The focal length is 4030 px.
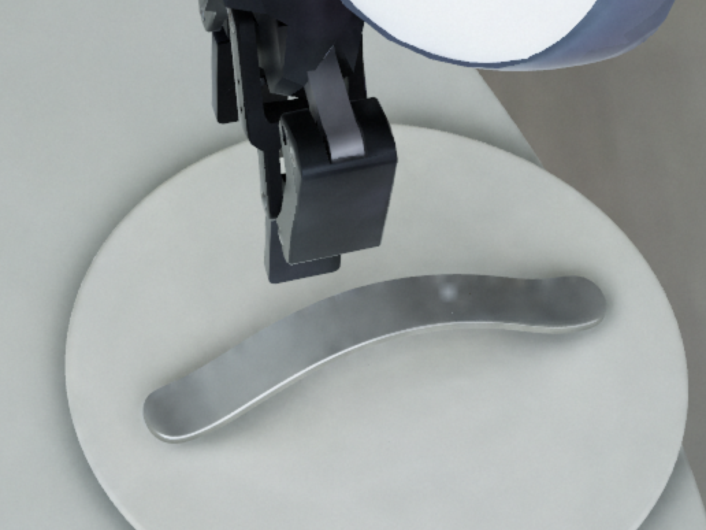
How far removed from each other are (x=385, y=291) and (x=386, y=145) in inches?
8.72

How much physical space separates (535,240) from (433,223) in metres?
0.035

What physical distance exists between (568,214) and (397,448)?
0.113 metres

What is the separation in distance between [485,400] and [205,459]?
0.093 m

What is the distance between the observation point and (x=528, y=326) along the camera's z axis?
130.2 cm

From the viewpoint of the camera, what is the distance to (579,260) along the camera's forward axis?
133.6 cm

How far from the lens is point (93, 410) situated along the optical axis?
1.287m

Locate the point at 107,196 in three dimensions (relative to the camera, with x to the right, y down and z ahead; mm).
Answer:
(-82, -23, 1350)

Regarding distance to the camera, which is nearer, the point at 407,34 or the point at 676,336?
the point at 407,34

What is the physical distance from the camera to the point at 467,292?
4.251 ft

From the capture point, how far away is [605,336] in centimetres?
131.8

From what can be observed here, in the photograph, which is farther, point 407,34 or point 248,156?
point 248,156

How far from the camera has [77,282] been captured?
4.358 ft

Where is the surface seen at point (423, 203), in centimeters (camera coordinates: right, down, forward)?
(2.4, -2.1, 134.6)

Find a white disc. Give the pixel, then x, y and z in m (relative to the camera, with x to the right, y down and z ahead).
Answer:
(237, 427), at (-0.037, 0.052, 1.287)

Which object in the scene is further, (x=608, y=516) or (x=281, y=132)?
(x=608, y=516)

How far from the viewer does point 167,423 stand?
4.198ft

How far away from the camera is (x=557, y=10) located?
2.856ft
